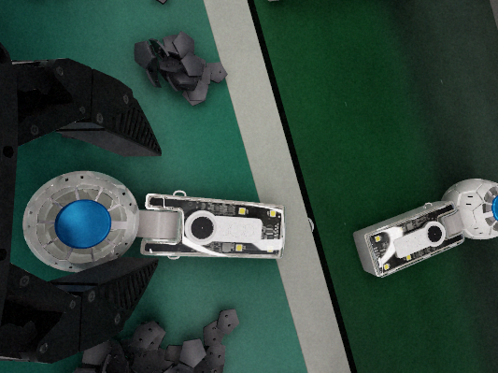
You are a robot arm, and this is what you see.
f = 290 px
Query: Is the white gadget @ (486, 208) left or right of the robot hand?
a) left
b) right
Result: b
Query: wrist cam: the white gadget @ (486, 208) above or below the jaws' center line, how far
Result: down 0.1 centimetres
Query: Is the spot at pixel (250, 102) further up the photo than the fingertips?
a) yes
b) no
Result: a
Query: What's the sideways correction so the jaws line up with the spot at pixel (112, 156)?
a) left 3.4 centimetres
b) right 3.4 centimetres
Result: a
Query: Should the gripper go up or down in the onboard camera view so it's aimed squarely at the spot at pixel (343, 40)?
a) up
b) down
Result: a
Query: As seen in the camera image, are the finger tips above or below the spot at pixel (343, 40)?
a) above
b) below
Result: b
